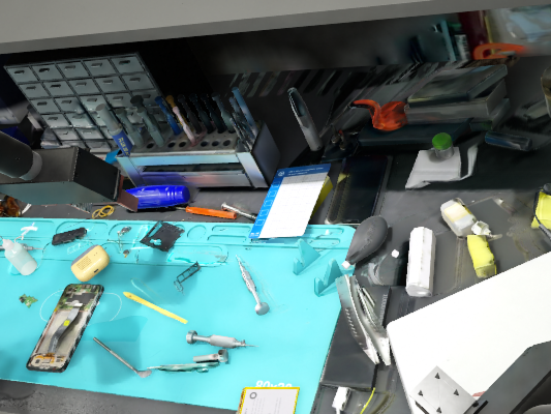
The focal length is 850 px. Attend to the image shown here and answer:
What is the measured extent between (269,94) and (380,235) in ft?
1.51

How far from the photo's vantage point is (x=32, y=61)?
1.45 metres

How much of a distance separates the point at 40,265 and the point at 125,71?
1.177 feet

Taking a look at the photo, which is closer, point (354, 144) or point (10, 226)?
point (354, 144)

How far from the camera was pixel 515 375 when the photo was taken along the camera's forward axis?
1.729 ft

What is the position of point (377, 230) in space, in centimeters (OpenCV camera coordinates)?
(14.3, 3.3, 118.7)

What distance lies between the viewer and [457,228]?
115.1cm

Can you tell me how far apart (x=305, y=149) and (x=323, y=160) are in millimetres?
53

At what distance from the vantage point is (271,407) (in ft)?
3.57

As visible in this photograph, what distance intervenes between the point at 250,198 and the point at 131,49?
1.003 ft

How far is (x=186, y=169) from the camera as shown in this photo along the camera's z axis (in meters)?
1.41

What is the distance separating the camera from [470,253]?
3.713ft

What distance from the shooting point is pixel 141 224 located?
4.667 feet

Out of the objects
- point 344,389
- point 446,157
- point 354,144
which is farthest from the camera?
point 354,144

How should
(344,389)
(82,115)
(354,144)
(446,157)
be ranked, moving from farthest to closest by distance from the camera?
(82,115) → (354,144) → (446,157) → (344,389)

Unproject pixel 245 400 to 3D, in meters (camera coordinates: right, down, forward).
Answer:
(-0.039, 0.252, 1.109)

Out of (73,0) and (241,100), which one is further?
(241,100)

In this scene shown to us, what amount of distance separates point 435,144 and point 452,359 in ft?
1.20

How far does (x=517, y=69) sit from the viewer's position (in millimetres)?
1355

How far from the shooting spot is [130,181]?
1.52 m

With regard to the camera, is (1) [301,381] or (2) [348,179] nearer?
(1) [301,381]

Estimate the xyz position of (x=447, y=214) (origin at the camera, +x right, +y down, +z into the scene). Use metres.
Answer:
(0.238, 0.011, 1.174)

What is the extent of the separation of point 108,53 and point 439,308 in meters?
0.69
